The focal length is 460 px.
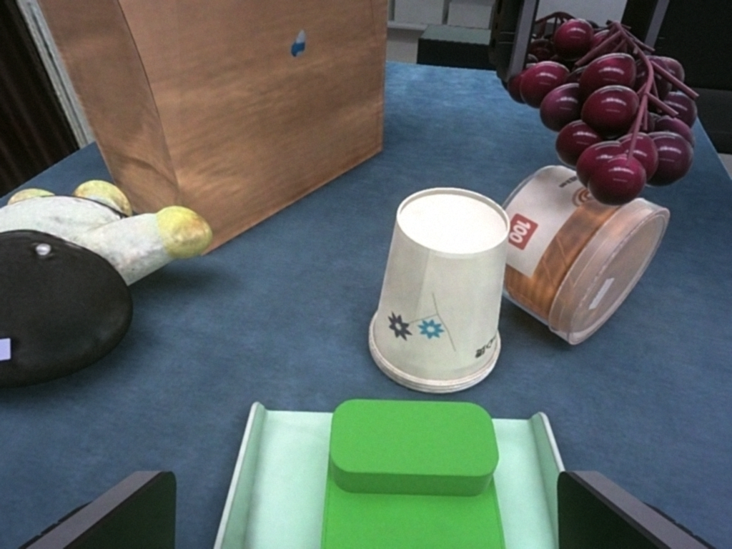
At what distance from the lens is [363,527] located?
6.07 inches

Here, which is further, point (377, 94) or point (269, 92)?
point (377, 94)

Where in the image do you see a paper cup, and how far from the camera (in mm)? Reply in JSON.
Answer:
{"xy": [430, 390], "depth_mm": 238}

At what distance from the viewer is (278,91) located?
314 mm

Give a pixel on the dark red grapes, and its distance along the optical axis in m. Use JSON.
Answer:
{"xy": [624, 129], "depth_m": 0.162}

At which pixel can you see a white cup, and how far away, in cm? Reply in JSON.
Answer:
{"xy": [457, 235], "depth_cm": 20.1}

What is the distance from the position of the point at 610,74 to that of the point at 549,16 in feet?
0.317

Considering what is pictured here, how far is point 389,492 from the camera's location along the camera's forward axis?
0.530 ft

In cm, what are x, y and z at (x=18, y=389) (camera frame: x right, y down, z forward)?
(-18.3, 6.1, 24.1)

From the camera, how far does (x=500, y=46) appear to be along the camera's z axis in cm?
21.0

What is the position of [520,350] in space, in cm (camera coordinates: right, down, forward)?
(8.8, 4.4, 26.3)

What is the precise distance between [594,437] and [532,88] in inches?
6.59

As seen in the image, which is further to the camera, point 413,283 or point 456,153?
point 456,153

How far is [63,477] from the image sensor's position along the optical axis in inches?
8.17

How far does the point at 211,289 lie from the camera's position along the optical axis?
29.8 cm

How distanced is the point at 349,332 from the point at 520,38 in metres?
0.174

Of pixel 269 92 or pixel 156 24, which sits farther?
pixel 269 92

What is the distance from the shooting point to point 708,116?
42.21 inches

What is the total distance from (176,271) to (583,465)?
0.265m

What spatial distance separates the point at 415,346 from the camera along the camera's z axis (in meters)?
0.224
